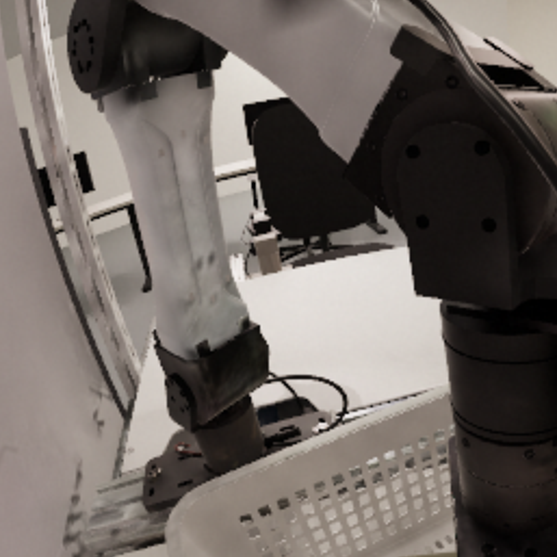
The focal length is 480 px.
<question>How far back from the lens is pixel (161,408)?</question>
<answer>Roughly 0.595 m from the viewpoint.</answer>
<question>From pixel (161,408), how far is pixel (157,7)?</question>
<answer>About 0.480 m apart.</answer>
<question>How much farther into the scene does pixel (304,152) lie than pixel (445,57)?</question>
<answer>Roughly 1.795 m farther from the camera.</answer>
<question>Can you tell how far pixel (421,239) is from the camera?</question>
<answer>Looks like 0.146 m.</answer>
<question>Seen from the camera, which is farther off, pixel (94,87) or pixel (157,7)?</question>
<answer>Pixel (94,87) is farther.</answer>
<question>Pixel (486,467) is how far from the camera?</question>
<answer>Around 0.169 m.</answer>
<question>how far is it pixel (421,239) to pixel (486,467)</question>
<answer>Just about 0.098 m.</answer>
